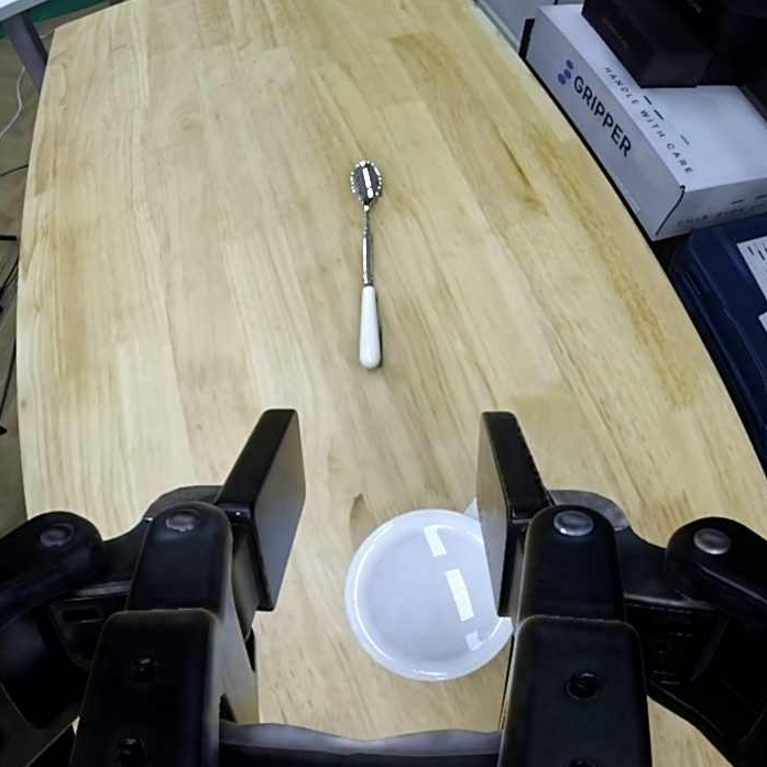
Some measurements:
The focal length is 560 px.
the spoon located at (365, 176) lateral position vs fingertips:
left by 3.2 centimeters
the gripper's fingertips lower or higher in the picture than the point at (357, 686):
higher
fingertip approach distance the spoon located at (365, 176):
35.7 centimeters
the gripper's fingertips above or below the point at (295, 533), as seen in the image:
above
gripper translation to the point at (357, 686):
left by 2.8 centimeters, then down by 22.4 centimeters, then forward by 11.0 centimeters
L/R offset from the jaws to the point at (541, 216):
right by 10.8 centimeters
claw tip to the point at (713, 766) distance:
35.7 centimeters
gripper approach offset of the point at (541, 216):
34.2 centimeters
